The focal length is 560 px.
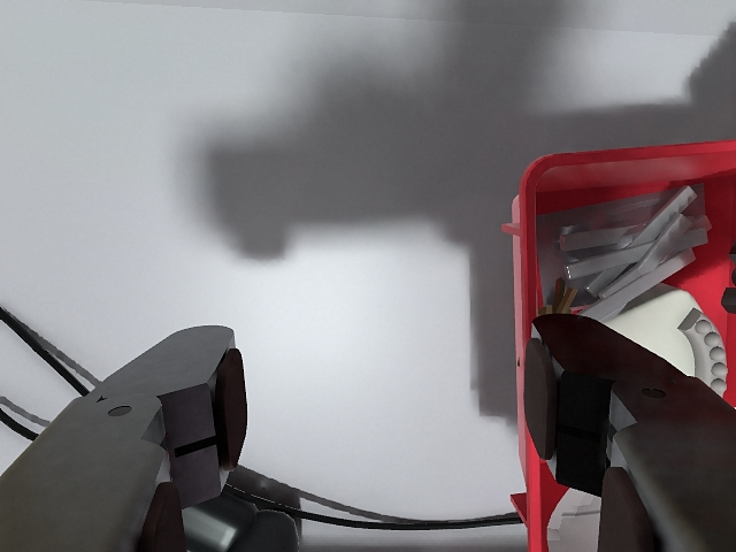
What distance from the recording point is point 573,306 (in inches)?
11.38

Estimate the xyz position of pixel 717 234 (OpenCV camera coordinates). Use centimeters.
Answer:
(18.5, -2.2, 29.5)

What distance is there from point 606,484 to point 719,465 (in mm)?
19

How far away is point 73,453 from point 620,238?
0.25m

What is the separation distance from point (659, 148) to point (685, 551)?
6.84 inches

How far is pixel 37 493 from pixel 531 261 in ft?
0.58

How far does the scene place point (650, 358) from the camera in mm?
146

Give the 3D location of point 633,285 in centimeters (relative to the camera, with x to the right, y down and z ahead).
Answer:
(12.9, 0.5, 27.0)

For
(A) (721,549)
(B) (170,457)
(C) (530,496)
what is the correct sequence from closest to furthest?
(A) (721,549), (B) (170,457), (C) (530,496)

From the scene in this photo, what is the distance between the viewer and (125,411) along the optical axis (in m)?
0.12

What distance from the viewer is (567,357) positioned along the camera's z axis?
14.8 cm

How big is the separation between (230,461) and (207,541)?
0.21 m

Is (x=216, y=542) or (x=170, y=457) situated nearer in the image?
(x=170, y=457)

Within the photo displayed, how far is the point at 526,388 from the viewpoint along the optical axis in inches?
6.85

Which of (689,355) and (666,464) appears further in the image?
(689,355)

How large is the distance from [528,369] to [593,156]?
93 mm

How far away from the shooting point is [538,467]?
234 millimetres

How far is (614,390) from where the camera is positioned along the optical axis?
12.6 centimetres

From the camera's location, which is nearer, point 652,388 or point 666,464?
point 666,464

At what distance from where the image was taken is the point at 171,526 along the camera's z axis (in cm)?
10.1

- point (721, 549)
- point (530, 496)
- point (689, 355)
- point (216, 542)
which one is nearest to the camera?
point (721, 549)

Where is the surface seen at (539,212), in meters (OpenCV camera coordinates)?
(0.088, -0.033, 0.283)

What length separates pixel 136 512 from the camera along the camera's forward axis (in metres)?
0.09
